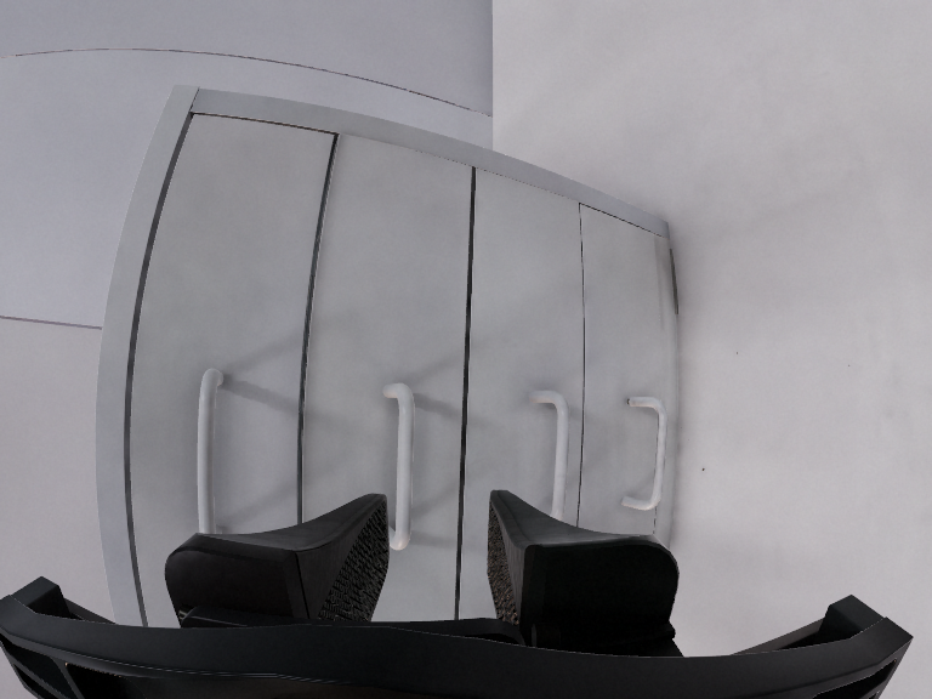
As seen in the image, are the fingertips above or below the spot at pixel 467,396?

The fingertips appear below the spot at pixel 467,396 in the image.

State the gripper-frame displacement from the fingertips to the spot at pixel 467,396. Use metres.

It's 0.009 metres to the right, 0.028 metres up and 0.083 metres forward.

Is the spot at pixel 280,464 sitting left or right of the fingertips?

Left, that's it.

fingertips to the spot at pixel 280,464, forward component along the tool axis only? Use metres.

Approx. 0.039 metres.

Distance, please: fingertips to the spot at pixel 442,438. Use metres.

I estimate 0.074 metres.

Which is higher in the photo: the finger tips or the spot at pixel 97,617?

The finger tips are higher in the photo.

